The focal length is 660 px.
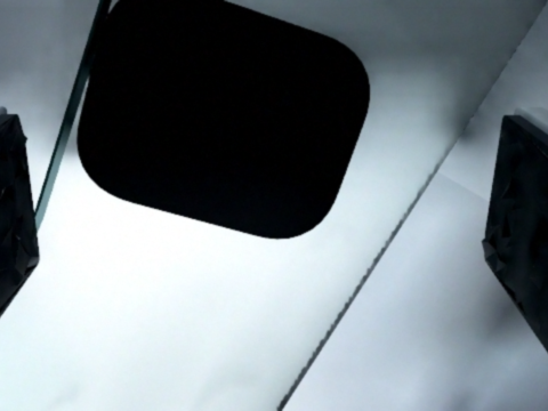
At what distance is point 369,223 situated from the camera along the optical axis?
0.137 m

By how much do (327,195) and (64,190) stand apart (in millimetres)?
51

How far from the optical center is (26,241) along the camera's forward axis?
91mm

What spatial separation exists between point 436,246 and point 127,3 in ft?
0.255

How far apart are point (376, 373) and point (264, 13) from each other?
0.081 m

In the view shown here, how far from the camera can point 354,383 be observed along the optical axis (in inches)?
5.75

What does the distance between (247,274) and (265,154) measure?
0.087 feet

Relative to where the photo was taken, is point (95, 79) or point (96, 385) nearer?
point (95, 79)

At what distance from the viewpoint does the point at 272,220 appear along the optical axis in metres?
0.133

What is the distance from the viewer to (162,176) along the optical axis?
12.7 centimetres

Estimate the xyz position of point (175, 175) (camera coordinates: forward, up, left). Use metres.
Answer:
(0.128, 0.006, 0.019)

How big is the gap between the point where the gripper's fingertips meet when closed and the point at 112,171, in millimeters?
44

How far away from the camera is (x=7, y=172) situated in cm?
8.5

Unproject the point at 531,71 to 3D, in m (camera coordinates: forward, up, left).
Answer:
(0.129, 0.026, -0.051)

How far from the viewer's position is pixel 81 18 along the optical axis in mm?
119

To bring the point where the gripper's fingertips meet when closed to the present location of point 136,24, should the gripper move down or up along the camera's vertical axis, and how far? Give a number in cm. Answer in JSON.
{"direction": "up", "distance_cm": 3.0}

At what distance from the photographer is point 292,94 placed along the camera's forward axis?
0.410ft

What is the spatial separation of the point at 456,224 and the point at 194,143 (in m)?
0.057

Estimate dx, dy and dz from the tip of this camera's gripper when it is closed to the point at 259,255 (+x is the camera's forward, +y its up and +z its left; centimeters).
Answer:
(4.4, -1.3, 0.2)

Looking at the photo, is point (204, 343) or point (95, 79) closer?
point (95, 79)

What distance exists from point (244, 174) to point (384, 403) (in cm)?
6.3

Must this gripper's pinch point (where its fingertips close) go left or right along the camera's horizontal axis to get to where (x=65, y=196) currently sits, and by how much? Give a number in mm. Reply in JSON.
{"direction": "left", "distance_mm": 39}

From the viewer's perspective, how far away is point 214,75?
0.122 m

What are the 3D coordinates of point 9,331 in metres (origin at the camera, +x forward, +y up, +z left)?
(0.137, -0.026, 0.054)
